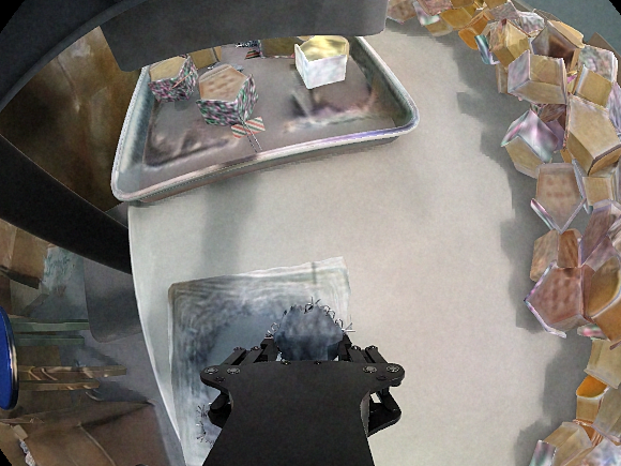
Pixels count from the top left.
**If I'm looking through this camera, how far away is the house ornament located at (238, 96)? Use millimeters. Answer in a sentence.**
It's 242 millimetres away.

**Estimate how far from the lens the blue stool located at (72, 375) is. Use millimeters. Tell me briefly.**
Estimated at 523 millimetres.

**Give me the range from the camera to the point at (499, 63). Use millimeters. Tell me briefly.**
Roughly 294 millimetres from the viewpoint.

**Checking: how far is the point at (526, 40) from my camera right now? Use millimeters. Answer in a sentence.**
It's roughly 216 millimetres from the lens.

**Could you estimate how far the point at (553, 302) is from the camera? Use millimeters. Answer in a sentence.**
That's 165 millimetres.

